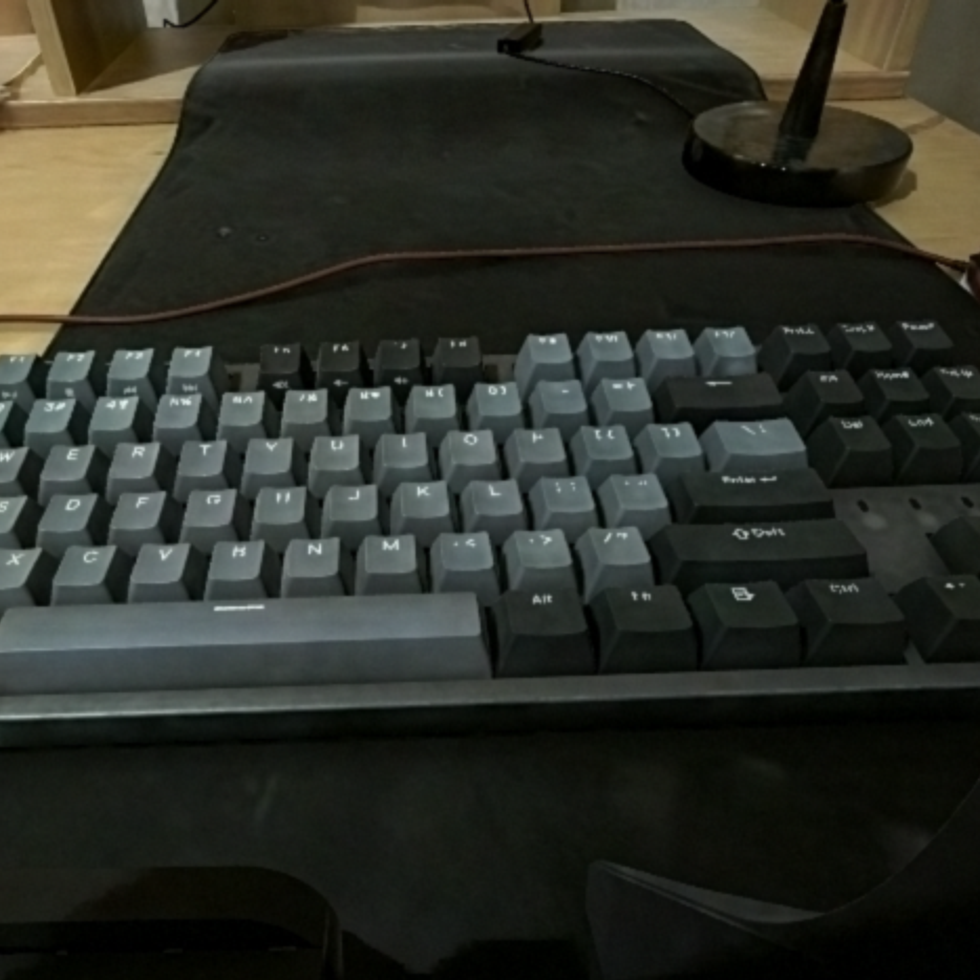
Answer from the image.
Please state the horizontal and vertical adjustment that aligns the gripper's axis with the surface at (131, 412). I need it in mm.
76 mm left, 57 mm up
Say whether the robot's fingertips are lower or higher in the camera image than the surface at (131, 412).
lower
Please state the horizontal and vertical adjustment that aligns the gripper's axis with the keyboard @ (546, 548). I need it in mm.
39 mm right, 37 mm up
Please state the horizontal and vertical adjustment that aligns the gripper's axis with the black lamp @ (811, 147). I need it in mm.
232 mm right, 131 mm up
